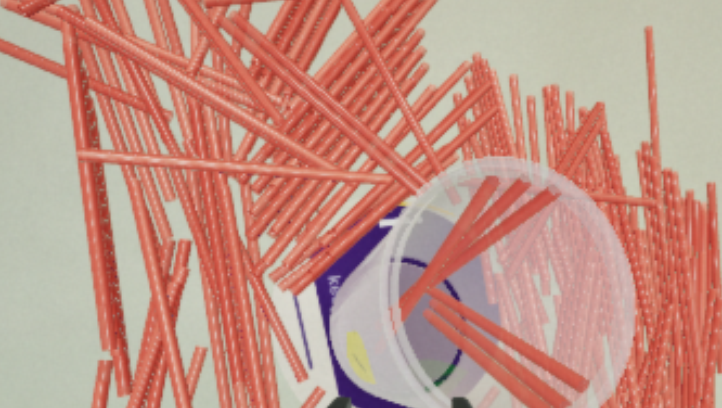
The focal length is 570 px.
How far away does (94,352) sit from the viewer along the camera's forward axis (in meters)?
0.258

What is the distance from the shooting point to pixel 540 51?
367mm

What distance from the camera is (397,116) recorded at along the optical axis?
32.7 cm

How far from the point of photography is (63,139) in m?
0.281

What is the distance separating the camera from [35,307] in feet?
0.847

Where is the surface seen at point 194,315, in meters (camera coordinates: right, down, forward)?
(-0.074, 0.053, 0.271)

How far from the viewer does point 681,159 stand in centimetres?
37.3

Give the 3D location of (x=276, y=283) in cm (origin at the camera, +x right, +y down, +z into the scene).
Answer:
(-3.9, 4.0, 28.4)

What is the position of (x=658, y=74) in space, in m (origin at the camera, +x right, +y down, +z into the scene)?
(0.214, -0.092, 0.389)

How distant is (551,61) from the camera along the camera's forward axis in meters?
0.367

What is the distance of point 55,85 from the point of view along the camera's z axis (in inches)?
11.33

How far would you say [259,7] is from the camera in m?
0.325
